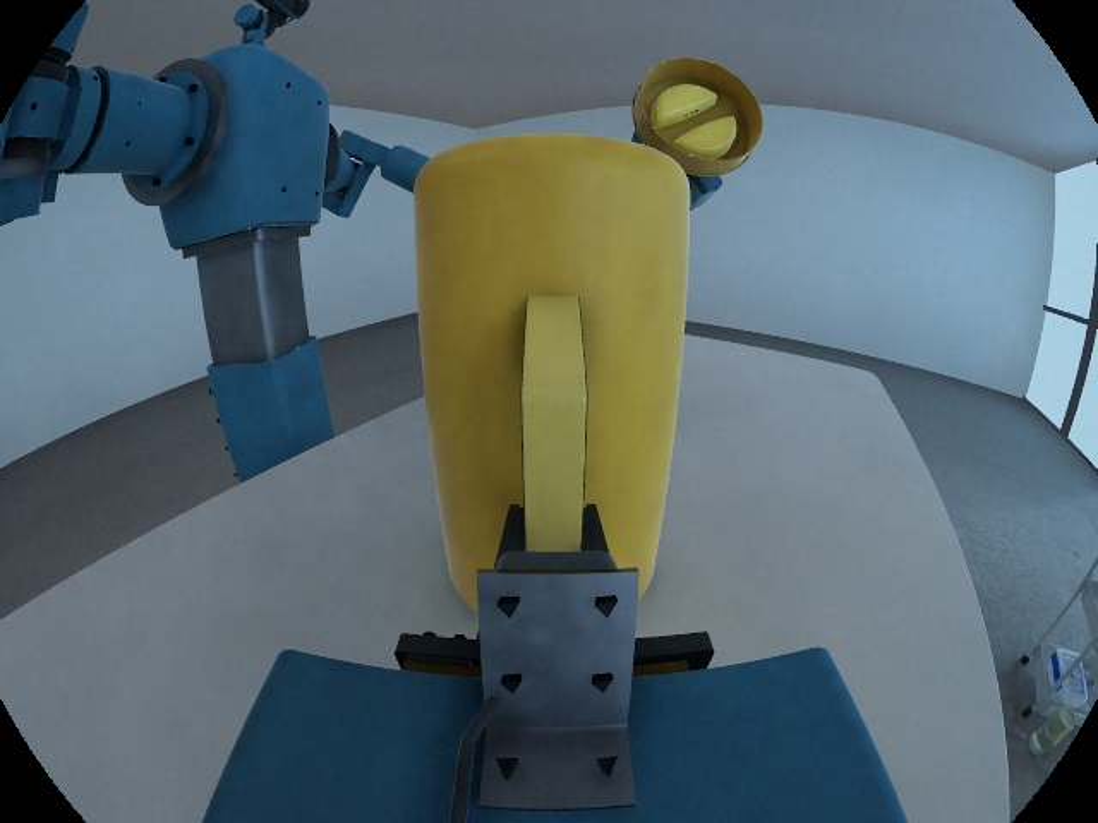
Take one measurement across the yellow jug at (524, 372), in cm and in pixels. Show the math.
True size: about 12.3 cm
Edges: (422, 372), (681, 372)
Size in the image = 681 - 422 = 259 px
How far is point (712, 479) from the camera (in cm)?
40.5
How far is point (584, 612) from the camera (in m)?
0.066
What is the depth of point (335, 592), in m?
0.262
